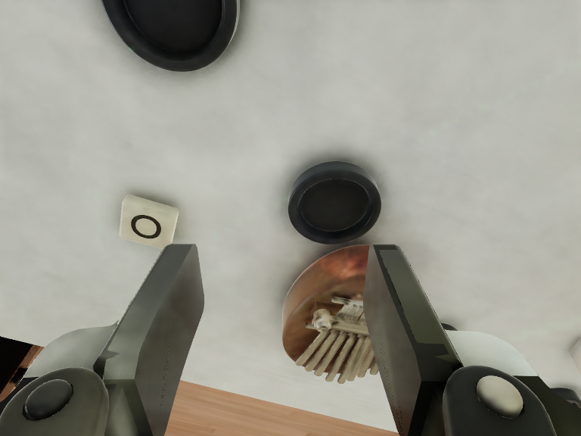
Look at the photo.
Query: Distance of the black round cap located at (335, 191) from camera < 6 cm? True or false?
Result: False.
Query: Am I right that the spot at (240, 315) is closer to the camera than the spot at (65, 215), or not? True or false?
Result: False.
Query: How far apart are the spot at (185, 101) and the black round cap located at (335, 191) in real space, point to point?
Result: 5.4 cm.
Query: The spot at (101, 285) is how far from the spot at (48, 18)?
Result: 10.7 cm.
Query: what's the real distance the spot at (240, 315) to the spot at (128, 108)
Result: 10.5 cm.
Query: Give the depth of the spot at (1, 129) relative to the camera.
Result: 10.8 cm.
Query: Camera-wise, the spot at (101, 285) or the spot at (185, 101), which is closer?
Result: The spot at (185, 101).
